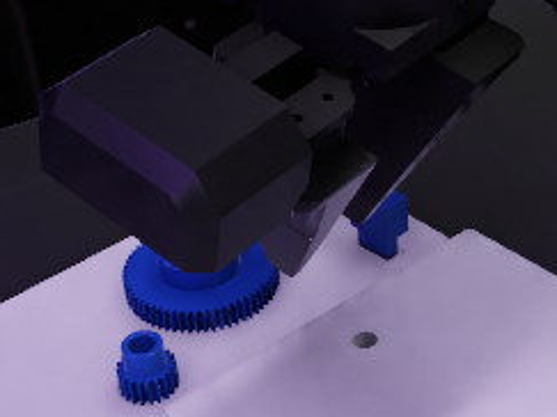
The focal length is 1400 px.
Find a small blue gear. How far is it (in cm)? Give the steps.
Pixel: (136, 367)
Edge pixels: (147, 330), (147, 400)
Span in the image = 400 - 330 = 70 px
Actual span ≈ 2.5 cm
Distance = focal length × actual span / span in the image = 1400 × 2.5 / 70 = 50.0 cm
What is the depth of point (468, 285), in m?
0.520
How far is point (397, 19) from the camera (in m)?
0.352
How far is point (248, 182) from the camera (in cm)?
33.0
